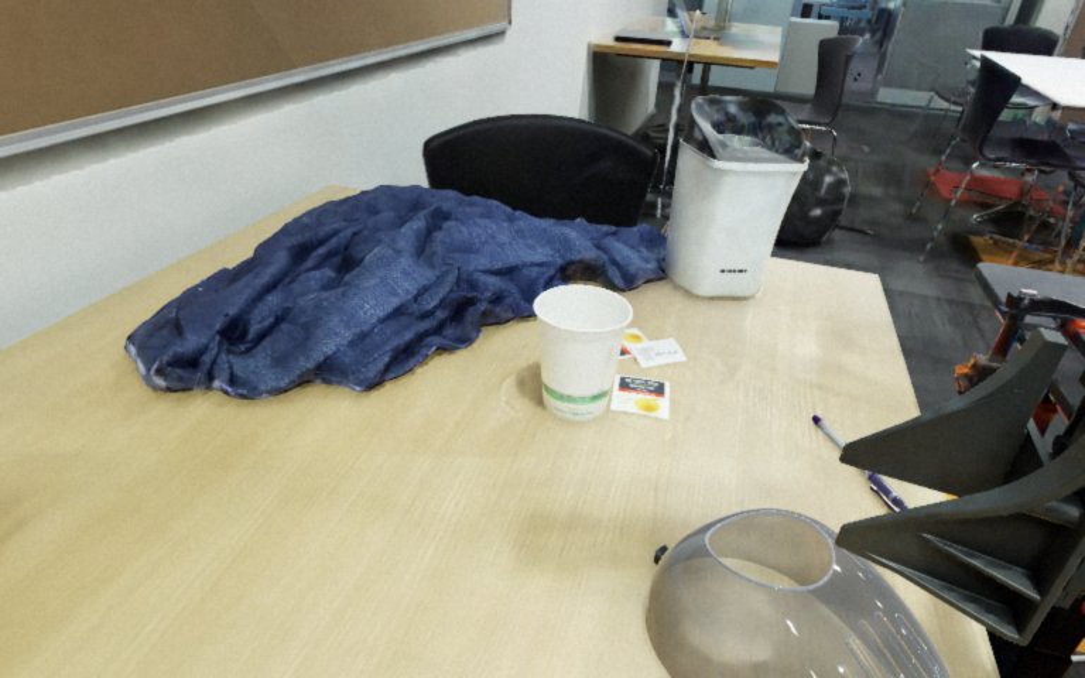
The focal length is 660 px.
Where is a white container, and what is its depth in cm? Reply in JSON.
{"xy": [731, 147], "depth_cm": 79.7}
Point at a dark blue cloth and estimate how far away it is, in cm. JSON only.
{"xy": [427, 260], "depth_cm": 76.3}
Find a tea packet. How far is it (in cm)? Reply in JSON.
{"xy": [656, 403], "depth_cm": 65.6}
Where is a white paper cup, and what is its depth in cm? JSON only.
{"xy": [592, 326], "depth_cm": 65.0}
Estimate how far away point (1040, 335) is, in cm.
33.4
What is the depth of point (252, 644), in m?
0.41
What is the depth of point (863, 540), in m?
0.31
